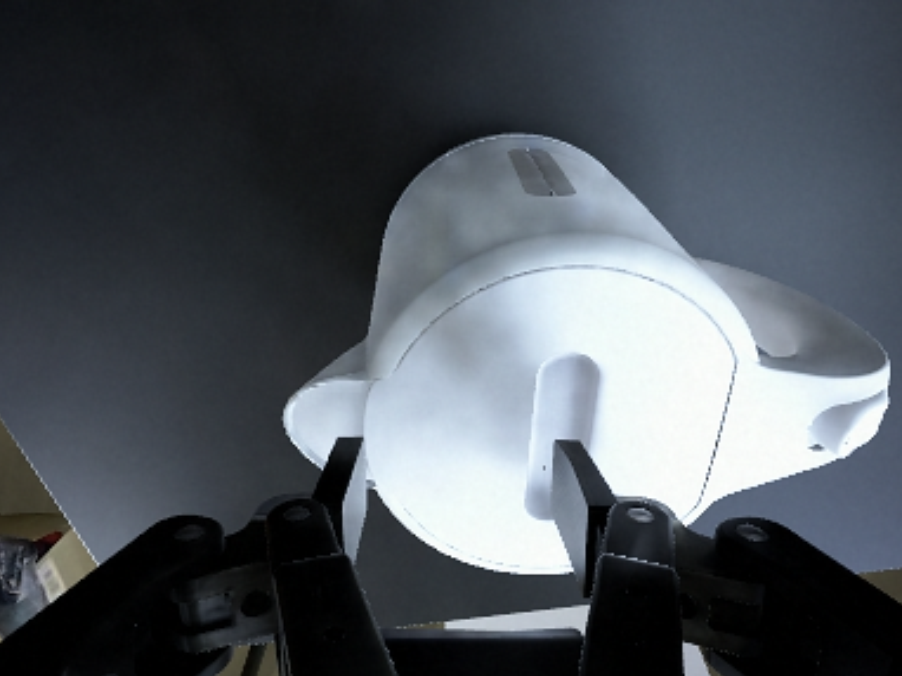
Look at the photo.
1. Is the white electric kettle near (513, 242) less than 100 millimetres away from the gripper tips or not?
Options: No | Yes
Yes
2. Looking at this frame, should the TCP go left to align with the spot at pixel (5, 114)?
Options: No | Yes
Yes
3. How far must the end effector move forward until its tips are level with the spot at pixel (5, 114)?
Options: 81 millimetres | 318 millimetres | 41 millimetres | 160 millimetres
160 millimetres
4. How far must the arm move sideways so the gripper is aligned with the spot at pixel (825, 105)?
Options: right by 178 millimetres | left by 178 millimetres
right by 178 millimetres
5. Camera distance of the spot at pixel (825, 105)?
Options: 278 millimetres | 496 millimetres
278 millimetres
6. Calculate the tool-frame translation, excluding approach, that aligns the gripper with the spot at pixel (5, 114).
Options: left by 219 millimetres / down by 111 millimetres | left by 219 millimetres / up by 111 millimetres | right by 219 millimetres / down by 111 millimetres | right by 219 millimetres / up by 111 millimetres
left by 219 millimetres / up by 111 millimetres
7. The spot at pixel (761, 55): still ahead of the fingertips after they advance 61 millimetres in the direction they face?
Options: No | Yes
Yes
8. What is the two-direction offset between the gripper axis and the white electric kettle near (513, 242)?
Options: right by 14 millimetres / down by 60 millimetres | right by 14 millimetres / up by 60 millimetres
right by 14 millimetres / up by 60 millimetres
